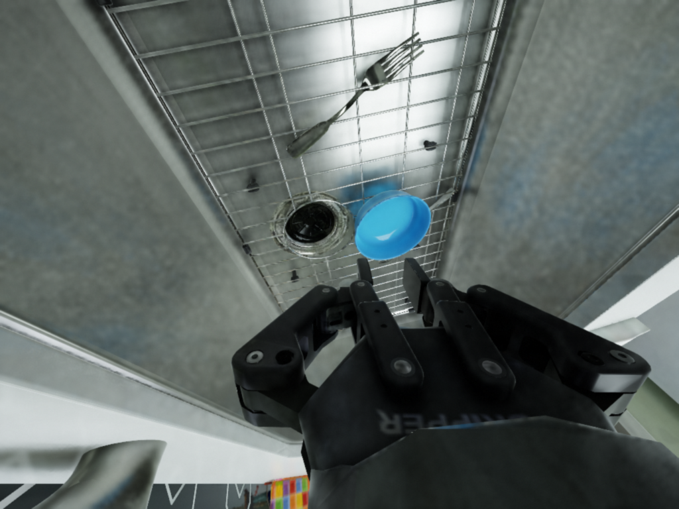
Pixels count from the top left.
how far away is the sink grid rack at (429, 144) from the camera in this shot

31.0cm

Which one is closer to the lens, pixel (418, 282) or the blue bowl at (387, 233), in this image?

pixel (418, 282)

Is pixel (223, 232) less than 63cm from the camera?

yes

